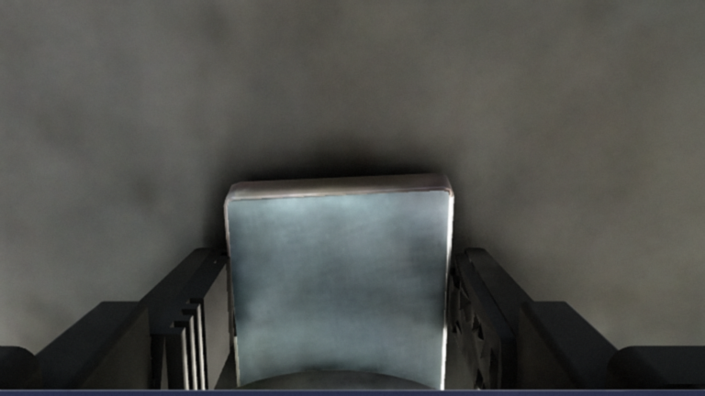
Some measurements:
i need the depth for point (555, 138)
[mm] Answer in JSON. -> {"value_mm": 107}
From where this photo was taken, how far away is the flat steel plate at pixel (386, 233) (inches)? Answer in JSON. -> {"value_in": 4.2}
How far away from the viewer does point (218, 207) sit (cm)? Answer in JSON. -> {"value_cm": 11.2}
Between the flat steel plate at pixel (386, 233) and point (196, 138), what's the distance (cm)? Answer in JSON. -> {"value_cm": 3.6}
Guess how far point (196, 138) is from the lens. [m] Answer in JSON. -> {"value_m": 0.107}
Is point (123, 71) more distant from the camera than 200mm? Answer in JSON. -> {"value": false}
